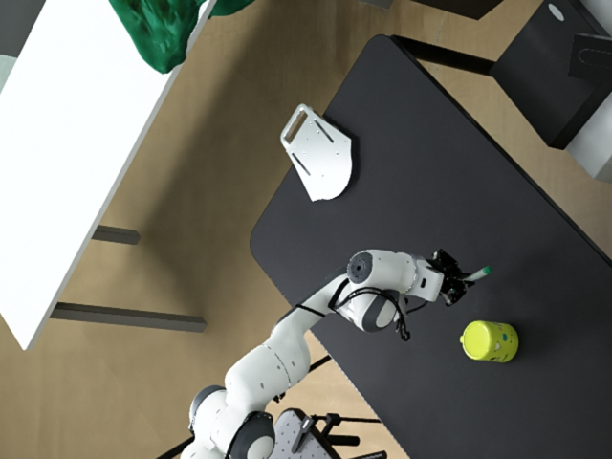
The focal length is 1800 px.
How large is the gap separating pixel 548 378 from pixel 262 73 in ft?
7.14

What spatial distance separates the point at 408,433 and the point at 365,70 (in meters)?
0.91

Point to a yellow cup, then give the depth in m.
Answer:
(500,338), 3.957 m

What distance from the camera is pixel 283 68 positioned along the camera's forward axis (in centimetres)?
575.8

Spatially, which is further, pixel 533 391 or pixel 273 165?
pixel 273 165

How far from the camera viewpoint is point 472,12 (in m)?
4.95

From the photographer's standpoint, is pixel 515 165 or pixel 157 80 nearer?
pixel 515 165

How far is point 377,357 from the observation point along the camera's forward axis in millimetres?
4306

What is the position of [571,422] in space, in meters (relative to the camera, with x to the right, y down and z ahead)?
(0.572, 0.415, 3.874)

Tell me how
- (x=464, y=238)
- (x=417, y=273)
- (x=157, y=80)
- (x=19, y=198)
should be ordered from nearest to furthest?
(x=417, y=273), (x=464, y=238), (x=157, y=80), (x=19, y=198)

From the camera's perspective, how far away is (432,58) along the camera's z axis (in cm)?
450.8

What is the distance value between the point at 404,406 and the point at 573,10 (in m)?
1.00

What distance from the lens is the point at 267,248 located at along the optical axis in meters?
4.63

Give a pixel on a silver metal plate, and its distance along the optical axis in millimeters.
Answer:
(333, 172), 4459 millimeters

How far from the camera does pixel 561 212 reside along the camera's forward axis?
3967 mm

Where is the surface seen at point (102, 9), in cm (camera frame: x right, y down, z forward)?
(-59.9, -65.0, 530.0)

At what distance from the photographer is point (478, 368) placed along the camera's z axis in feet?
13.37

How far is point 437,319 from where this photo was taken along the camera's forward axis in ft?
13.72

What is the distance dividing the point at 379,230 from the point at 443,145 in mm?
275
